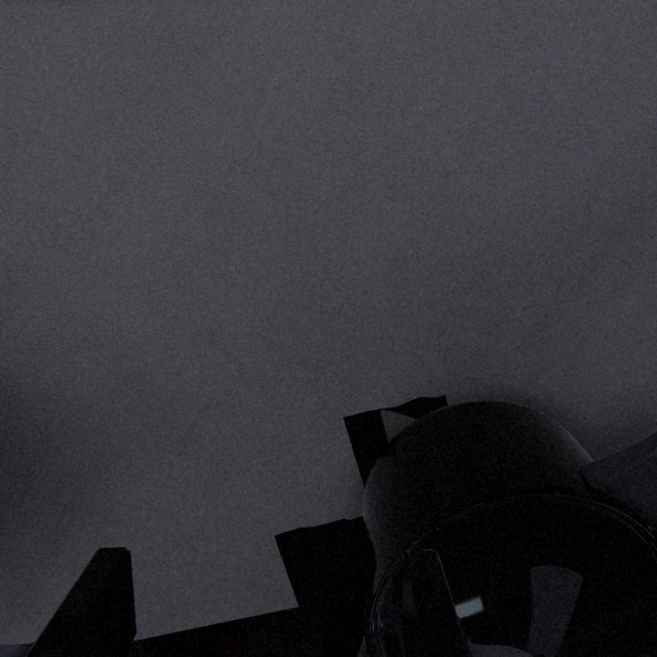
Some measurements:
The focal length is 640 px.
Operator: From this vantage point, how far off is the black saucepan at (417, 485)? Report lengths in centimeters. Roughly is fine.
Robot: approximately 25 cm
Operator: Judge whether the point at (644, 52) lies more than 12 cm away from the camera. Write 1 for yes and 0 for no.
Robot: 1
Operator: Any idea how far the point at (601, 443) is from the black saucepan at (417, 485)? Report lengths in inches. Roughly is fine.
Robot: approximately 5 in
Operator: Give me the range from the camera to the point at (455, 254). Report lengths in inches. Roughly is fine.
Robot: approximately 11 in
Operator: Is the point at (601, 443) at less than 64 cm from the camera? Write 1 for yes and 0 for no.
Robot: 1
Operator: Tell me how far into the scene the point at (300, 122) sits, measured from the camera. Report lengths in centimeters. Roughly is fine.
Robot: approximately 26 cm
